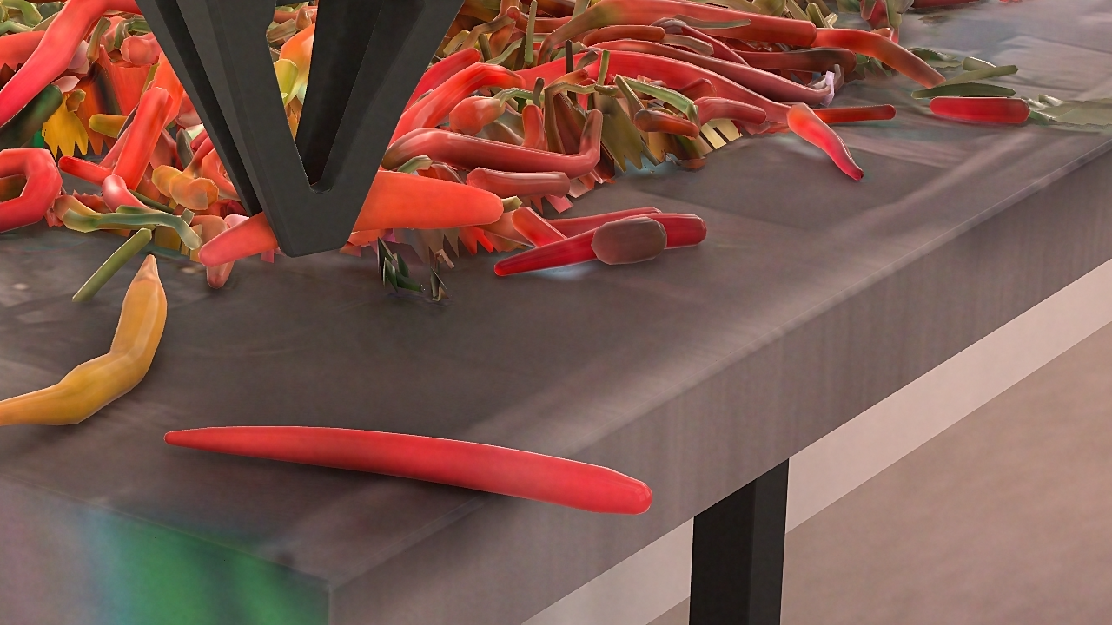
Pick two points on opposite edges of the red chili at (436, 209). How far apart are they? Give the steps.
Actual size ~ 1.1 cm
Opposite edges: (435, 178), (437, 228)
Size in pixels = sqrt((437 - 435)**2 + (228 - 178)**2) = 50 px
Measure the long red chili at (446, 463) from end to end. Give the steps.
Actual size ~ 9.4 cm
Opposite edges: (216, 427), (652, 496)
Size in pixels = sqrt((652 - 216)**2 + (496 - 427)**2) = 441 px
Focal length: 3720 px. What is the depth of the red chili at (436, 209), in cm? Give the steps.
Depth = focal length * actual size / size in pixels = 3720 * 1.1 / 50 = 81.8 cm
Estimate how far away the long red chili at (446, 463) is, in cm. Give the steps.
Depth = focal length * actual size / size in pixels = 3720 * 9.4 / 441 = 79.3 cm
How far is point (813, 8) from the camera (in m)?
1.049
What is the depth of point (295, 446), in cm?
76.5
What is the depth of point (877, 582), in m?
2.399
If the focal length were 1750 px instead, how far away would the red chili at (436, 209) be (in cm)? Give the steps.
Depth = focal length * actual size / size in pixels = 1750 * 1.1 / 50 = 38.5 cm
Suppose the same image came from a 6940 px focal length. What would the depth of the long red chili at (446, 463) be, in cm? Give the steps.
Depth = focal length * actual size / size in pixels = 6940 * 9.4 / 441 = 147.9 cm
